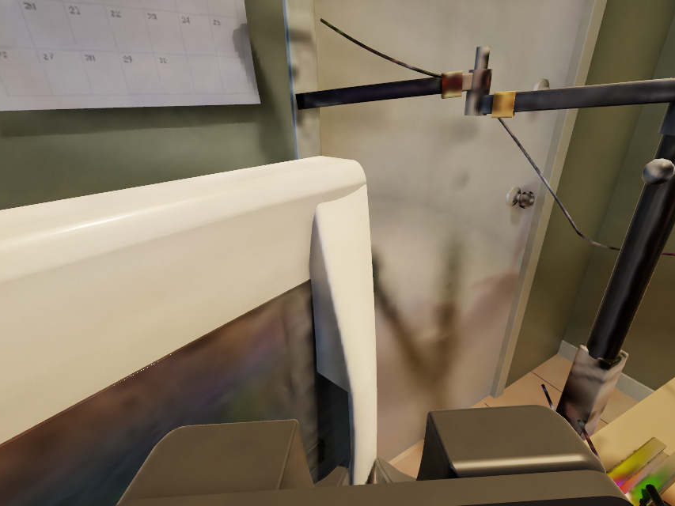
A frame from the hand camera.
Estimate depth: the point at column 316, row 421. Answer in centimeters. Estimated at 12.8 centimeters.
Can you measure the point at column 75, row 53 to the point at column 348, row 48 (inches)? I'd say 15.9 inches.
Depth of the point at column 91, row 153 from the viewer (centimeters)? 47.5 centimeters.
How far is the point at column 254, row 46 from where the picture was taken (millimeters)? The camera is 516 millimeters from the point at column 254, row 46.
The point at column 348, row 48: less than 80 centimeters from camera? yes
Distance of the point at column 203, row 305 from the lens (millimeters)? About 83 millimeters from the camera.
